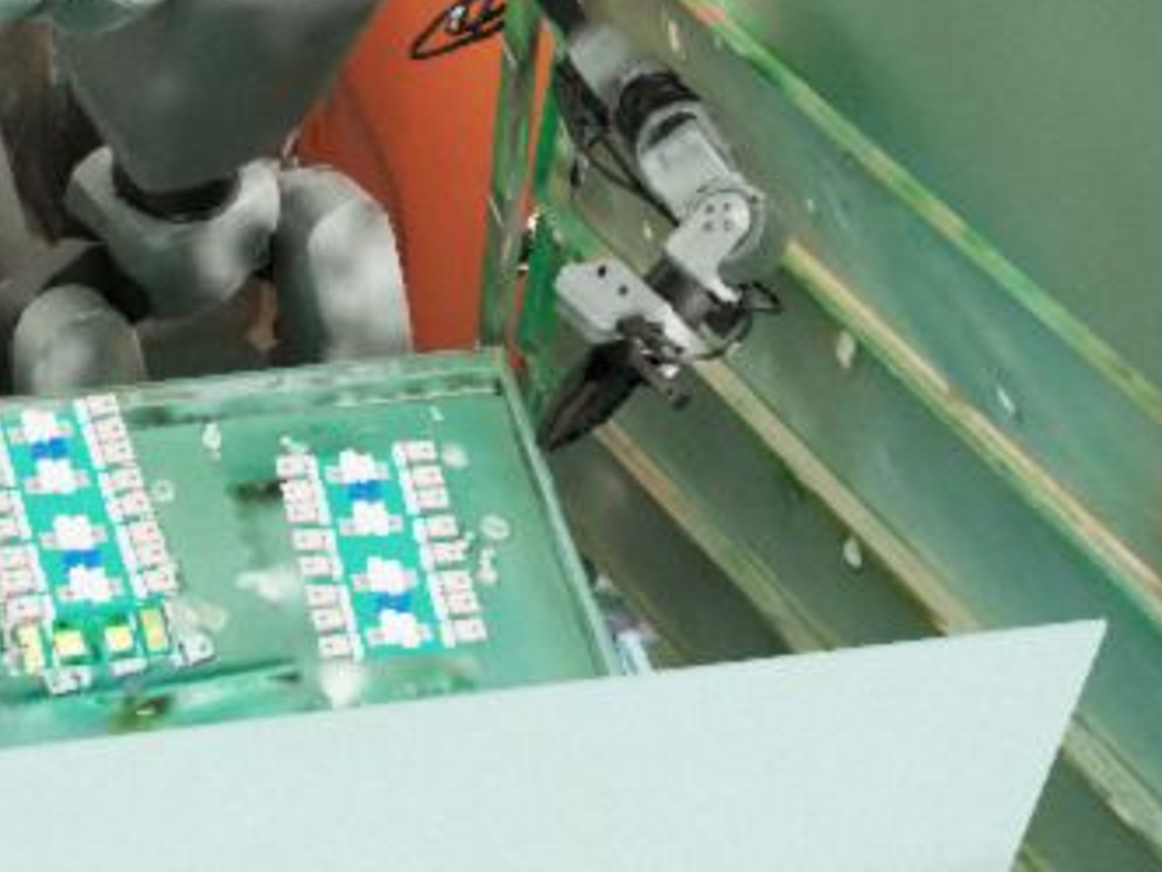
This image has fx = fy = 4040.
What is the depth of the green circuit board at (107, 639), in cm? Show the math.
Real span ≈ 8.5 cm
Edge pixels: (28, 651), (167, 631)
Apparent span = √((167 - 28)² + (651 - 631)²) = 140 px
Depth = focal length × real span / apparent span = 4040 × 8.5 / 140 = 245.3 cm
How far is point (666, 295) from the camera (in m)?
2.498
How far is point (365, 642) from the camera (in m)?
2.481
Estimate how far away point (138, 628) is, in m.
2.451
